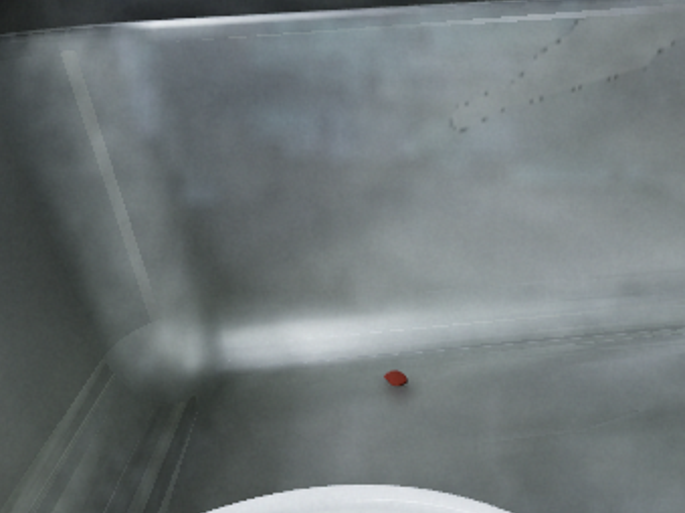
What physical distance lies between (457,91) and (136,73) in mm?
115

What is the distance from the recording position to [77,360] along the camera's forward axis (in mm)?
242

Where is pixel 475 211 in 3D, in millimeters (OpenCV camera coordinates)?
(57, -18, 271)

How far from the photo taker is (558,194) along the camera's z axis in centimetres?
26.7

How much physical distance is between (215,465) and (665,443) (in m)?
0.156

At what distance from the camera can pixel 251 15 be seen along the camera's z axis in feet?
0.833

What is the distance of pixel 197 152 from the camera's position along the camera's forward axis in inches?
10.61

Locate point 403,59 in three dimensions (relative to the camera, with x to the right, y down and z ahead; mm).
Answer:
(25, -71, 254)

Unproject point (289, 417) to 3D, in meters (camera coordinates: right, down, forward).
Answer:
(-0.018, 0.061, 0.249)

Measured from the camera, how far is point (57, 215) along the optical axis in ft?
0.814

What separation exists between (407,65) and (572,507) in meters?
0.168

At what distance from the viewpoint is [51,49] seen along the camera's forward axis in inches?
9.73

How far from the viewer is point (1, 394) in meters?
0.198

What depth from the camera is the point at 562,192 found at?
26.7cm

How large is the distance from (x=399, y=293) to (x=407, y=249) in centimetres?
2.0

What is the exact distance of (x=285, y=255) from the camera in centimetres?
28.2

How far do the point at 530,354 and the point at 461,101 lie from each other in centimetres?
10.5
